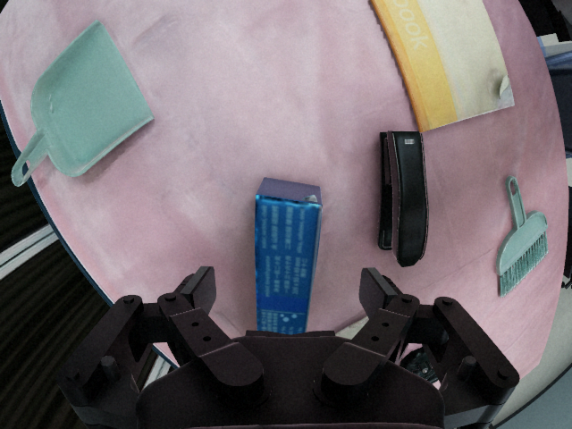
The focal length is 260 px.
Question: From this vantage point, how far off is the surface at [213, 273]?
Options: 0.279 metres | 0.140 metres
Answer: 0.140 metres

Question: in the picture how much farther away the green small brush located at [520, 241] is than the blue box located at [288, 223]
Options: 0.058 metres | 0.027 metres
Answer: 0.058 metres

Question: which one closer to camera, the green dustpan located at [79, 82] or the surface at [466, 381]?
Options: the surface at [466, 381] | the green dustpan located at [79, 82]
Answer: the surface at [466, 381]

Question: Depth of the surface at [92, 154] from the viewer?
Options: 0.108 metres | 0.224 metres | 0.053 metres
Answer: 0.224 metres

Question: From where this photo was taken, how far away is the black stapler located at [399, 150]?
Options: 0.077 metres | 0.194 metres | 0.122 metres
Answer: 0.194 metres

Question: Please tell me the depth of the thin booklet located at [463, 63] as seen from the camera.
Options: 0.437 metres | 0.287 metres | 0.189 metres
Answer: 0.189 metres

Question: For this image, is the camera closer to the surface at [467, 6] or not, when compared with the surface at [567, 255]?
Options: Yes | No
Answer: Yes

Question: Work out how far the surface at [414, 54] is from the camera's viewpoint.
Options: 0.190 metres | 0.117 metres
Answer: 0.190 metres

